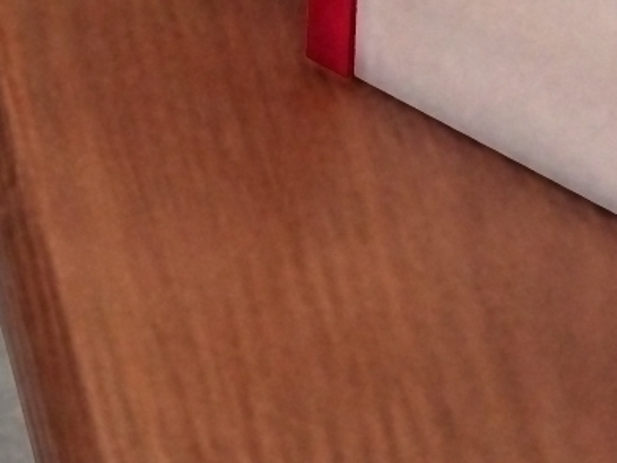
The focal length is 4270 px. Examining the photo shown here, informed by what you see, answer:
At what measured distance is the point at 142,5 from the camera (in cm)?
71.1

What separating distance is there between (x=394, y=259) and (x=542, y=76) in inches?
1.46

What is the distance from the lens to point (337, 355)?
661 millimetres

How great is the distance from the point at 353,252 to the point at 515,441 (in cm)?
4.5

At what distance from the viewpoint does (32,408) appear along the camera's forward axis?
2.182 feet

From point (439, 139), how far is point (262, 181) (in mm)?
30

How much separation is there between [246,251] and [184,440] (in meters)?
0.039

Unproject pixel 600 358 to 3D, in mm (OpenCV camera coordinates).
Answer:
(45, 20, 662)

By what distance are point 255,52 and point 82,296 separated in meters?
0.060

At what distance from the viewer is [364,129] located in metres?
0.693

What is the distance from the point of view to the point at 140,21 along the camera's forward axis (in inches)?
27.90

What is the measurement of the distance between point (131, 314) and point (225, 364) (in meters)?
0.018

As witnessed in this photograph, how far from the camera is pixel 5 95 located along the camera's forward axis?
2.288ft

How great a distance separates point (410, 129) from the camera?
0.693 metres

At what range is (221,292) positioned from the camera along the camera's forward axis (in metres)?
0.669

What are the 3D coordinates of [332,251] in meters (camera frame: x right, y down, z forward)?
(0.004, 0.003, 0.676)

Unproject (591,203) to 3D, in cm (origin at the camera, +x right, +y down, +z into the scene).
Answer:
(4.5, -0.4, 68.3)

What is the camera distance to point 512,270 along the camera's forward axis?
0.674 meters
